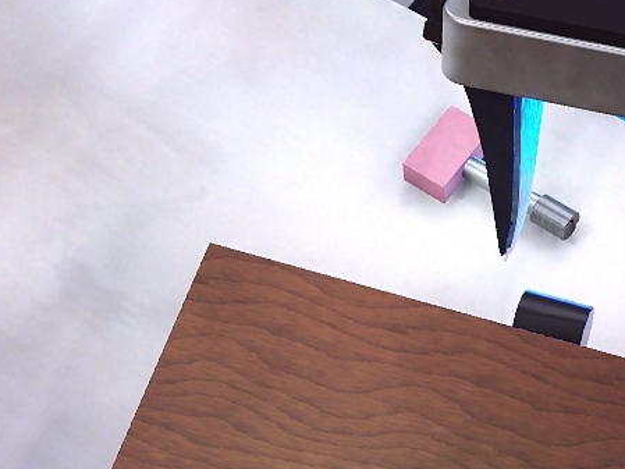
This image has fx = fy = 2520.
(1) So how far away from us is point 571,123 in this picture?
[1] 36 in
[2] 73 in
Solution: [1] 36 in
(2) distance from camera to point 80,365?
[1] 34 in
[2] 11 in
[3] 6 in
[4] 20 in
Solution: [1] 34 in
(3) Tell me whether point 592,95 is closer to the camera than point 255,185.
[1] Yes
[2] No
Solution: [1] Yes
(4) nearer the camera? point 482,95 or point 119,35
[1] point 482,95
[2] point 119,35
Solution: [1] point 482,95
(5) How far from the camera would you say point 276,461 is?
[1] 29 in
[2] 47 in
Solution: [1] 29 in
